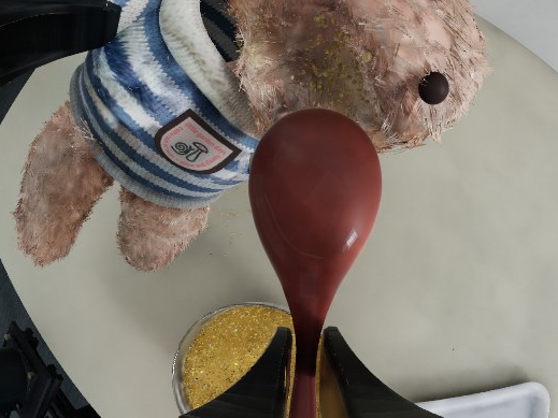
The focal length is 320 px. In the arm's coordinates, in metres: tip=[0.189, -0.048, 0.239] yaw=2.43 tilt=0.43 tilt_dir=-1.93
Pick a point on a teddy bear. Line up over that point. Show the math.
Teddy bear: pixel (136, 104)
Where the gripper would land: (329, 307)
Gap right in the image ≈ -0.068 m
Gap up in the image ≈ 0.091 m
Image right, in the arm's axes = (cos(yaw), sin(yaw)) = (cos(2.43), sin(2.43)) = (-0.757, 0.653)
Image up, in the arm's axes = (-sin(yaw), cos(yaw)) = (-0.653, -0.757)
Move = gap right * image right + gap up * image up = -0.068 * (-0.757, 0.653) + 0.091 * (-0.653, -0.757) = (-0.008, -0.113) m
New position = tip + move = (0.189, -0.048) + (-0.008, -0.113) = (0.181, -0.161) m
Length of the move = sqrt((-0.008)^2 + (-0.113)^2) = 0.113 m
Lined up before moving (within 0.02 m)? 0.113 >= 0.02, so no
